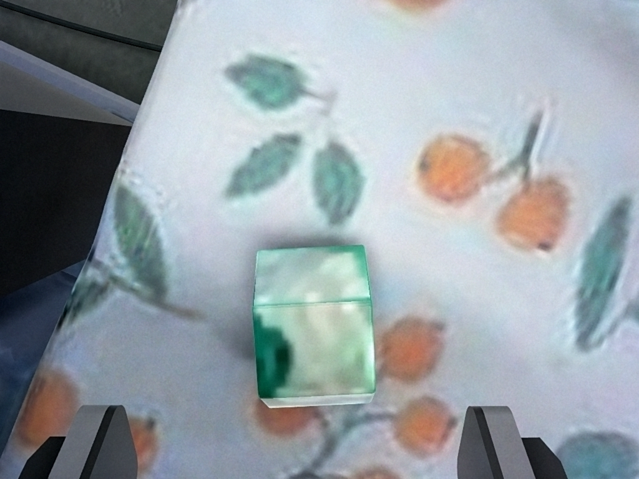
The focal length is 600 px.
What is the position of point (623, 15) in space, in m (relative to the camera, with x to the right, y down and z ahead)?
(0.093, -0.068, 0.185)

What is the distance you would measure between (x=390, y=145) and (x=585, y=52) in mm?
66

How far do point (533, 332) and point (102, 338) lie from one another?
14.1 centimetres

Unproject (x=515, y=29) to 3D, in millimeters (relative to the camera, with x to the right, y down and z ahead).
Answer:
(60, -64, 184)

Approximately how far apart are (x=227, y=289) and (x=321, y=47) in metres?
0.082

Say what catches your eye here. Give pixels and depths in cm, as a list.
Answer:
- green block (347, 258): 16.8 cm

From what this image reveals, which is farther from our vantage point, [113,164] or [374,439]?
[113,164]

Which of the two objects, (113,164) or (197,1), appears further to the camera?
(113,164)

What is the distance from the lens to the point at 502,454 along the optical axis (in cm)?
9.9

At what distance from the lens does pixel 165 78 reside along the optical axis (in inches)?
7.44

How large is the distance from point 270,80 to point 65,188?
0.323m

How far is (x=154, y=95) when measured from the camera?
0.190m

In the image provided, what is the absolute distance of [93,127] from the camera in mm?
456

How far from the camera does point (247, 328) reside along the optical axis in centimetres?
19.9

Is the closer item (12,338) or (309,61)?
(309,61)

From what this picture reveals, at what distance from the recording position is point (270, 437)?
205 mm

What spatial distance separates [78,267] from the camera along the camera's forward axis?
0.608m

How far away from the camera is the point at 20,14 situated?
900 millimetres
